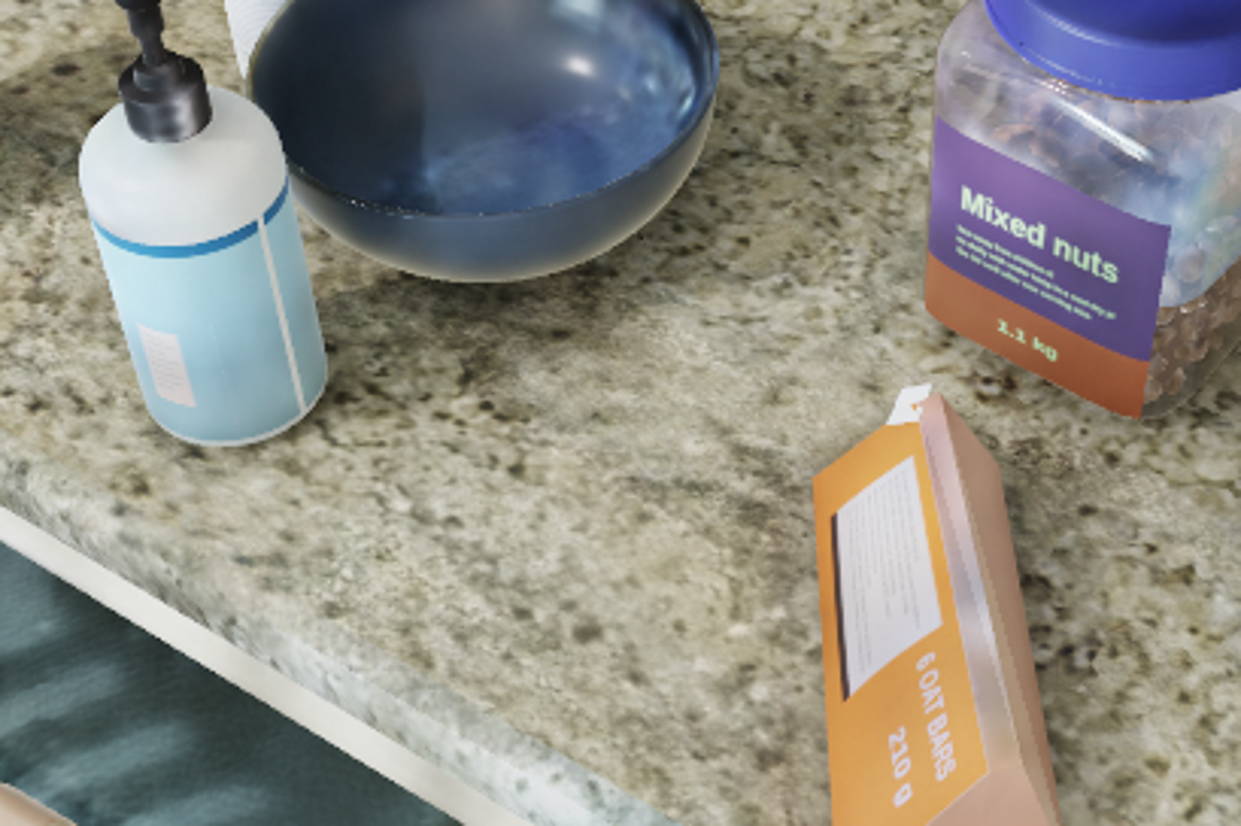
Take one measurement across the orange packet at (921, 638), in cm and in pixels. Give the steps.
Physical span ≈ 7.1 cm
Edges: (822, 649), (1028, 628)
Span in pixels = √((1028 − 822)² + (649 − 628)²) = 207 px
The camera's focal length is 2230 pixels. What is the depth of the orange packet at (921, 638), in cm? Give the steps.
Depth = focal length × physical span / span in pixels = 2230 × 7.1 / 207 = 76.5 cm
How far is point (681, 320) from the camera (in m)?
0.871
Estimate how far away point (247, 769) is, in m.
1.105
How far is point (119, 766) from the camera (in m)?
1.101
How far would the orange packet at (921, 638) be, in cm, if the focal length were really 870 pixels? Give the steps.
Depth = focal length × physical span / span in pixels = 870 × 7.1 / 207 = 29.8 cm
